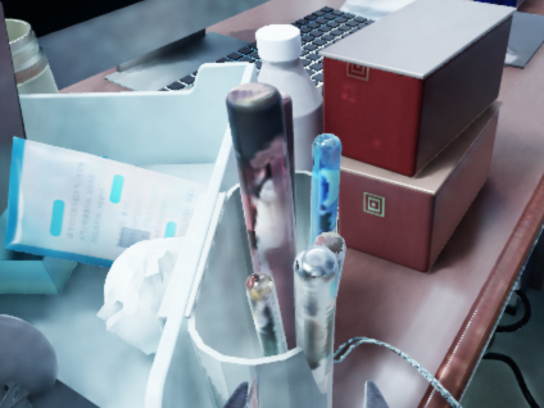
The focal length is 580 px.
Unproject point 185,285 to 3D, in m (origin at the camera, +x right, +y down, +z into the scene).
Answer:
(-0.025, 0.024, 0.172)

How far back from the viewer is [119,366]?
0.742 ft

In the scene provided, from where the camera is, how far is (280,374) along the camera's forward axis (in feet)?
0.503

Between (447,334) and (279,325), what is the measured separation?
0.885 feet

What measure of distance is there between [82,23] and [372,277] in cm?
36.4

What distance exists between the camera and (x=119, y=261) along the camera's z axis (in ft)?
0.687

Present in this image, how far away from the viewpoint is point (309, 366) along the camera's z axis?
15.7 centimetres

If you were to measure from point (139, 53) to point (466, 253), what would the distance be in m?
0.395

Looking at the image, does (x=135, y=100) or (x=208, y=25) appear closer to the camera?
(x=135, y=100)

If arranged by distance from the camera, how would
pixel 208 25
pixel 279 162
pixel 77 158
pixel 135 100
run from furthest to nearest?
pixel 208 25
pixel 135 100
pixel 77 158
pixel 279 162

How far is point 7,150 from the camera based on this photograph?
289mm

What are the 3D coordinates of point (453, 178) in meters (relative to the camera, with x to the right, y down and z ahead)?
(0.134, -0.018, 0.412)

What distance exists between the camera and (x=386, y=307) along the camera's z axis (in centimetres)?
40.6

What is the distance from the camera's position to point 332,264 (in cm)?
12.4

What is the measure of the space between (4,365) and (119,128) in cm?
16.5

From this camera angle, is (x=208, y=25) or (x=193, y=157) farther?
(x=208, y=25)

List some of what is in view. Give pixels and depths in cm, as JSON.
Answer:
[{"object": "red box", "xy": [381, 117], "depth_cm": 38.1}, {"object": "blue pen", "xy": [325, 171], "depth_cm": 15.7}]

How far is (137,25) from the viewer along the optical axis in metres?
0.610
